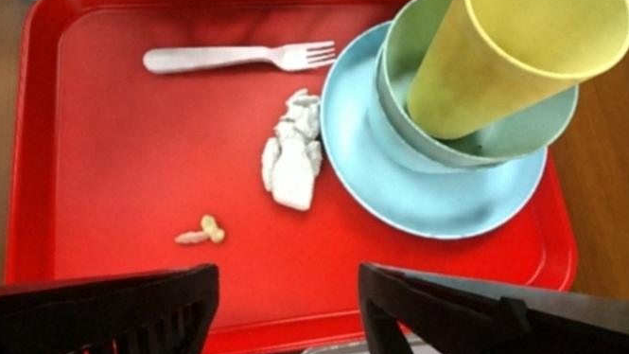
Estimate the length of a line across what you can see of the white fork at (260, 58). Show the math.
Physical size ~ 15.8 cm
Edge pixels: (143, 63), (334, 55)
Size in pixels = sqrt((334 - 143)**2 + (63 - 55)**2) = 191 px
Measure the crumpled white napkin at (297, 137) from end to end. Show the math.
Physical size ~ 8.5 cm
Edge pixels: (280, 203), (308, 96)
Size in pixels = sqrt((308 - 280)**2 + (203 - 96)**2) = 111 px
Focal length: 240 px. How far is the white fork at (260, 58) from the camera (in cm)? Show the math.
Depth = focal length * physical size / size in pixels = 240 * 15.8 / 191 = 19.9 cm
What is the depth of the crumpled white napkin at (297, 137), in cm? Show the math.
Depth = focal length * physical size / size in pixels = 240 * 8.5 / 111 = 18.4 cm
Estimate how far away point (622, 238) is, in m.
0.22
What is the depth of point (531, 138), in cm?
15.4
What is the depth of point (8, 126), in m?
0.19
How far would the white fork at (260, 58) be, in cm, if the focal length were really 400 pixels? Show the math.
Depth = focal length * physical size / size in pixels = 400 * 15.8 / 191 = 33.1 cm
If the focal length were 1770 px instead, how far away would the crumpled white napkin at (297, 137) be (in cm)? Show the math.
Depth = focal length * physical size / size in pixels = 1770 * 8.5 / 111 = 135.5 cm
